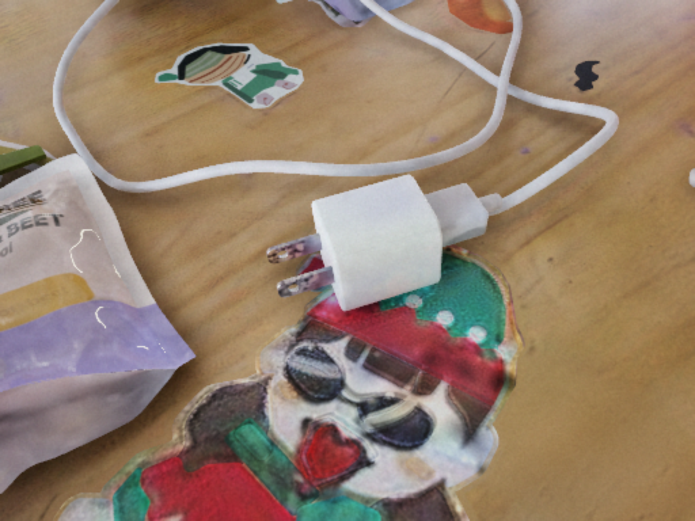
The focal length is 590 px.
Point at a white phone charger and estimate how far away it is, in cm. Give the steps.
Position in the image: (405, 247)
Endpoints: (371, 184), (404, 293)
Size in the image = √((404 − 371)² + (293 − 184)²) = 114 px
Real size ≈ 3.1 cm
Distance from the camera = focal length × real size / size in the image = 590 × 3.1 / 114 = 16.0 cm
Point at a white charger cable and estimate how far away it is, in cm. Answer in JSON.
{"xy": [73, 45], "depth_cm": 23.5}
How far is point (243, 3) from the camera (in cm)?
29.4
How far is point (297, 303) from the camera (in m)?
0.17
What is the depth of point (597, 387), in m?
0.15
